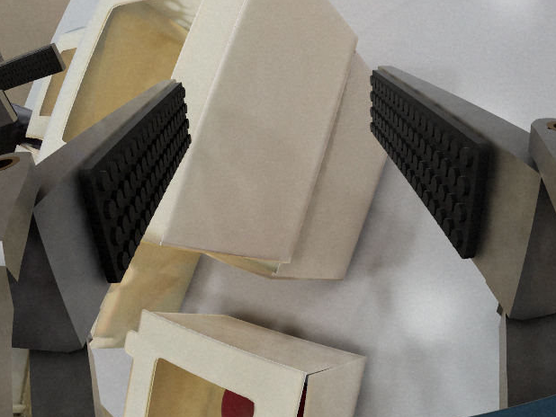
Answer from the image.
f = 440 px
Work out how much the end effector should move sideways and vertically to point at the point at column 198, row 124. Answer: left by 1.1 inches, down by 0.5 inches
Work out how much the end effector should move sideways and vertically to point at the point at column 220, row 48. Answer: left by 0.8 inches, up by 0.6 inches
Still short of the point at column 220, row 48 after the jaws advance 0.64 inches straight ahead? Answer: yes
How far forward along the gripper's axis does the point at column 198, row 124 sit relative to the gripper's fingertips? Answer: 0.9 inches
